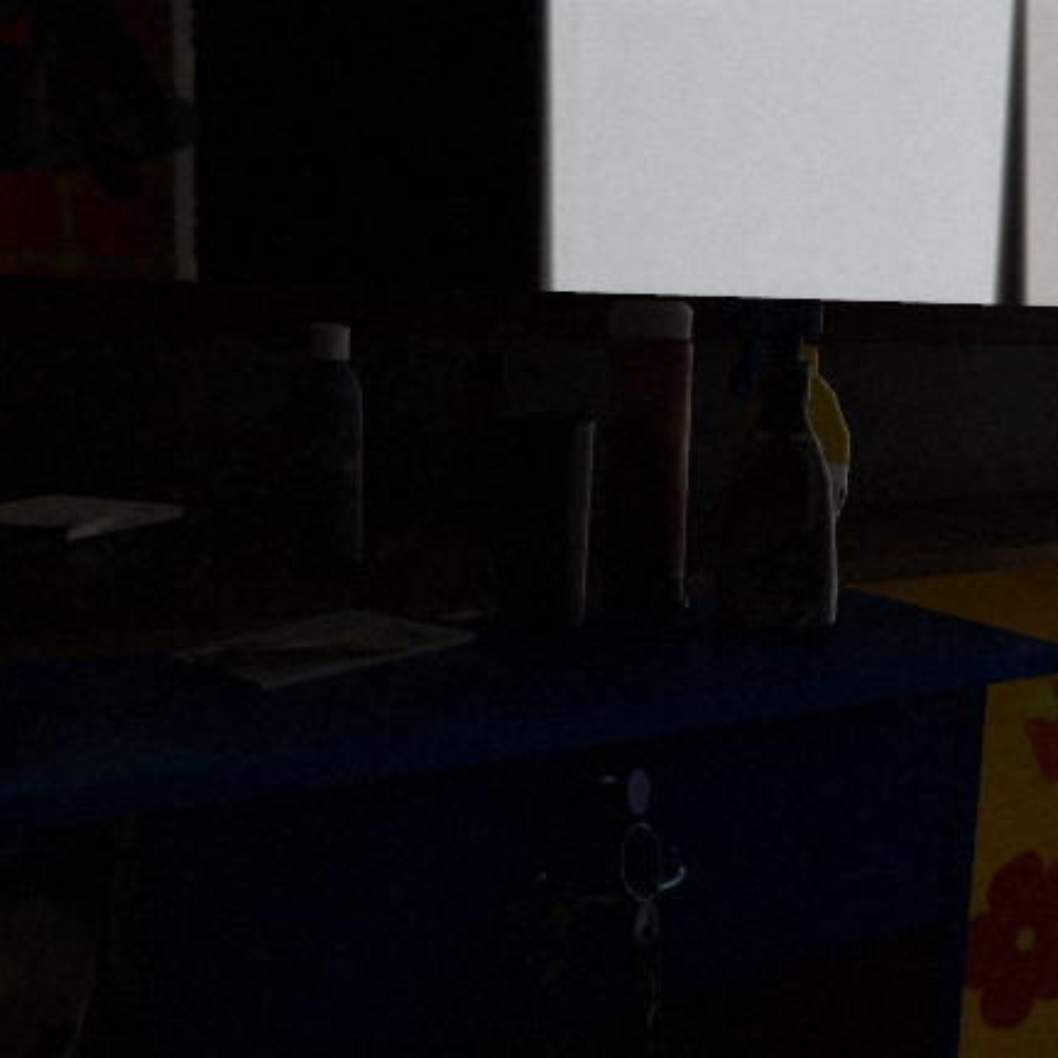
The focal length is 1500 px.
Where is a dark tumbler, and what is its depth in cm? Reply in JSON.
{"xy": [527, 598], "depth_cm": 85.2}
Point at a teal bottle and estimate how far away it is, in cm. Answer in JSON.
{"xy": [329, 471], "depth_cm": 104.7}
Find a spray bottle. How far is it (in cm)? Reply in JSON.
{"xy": [757, 527], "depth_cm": 86.0}
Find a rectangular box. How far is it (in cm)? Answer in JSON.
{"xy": [50, 552], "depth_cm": 85.4}
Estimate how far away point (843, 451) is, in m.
1.17
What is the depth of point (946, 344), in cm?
153.7
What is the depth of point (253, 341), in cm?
116.2
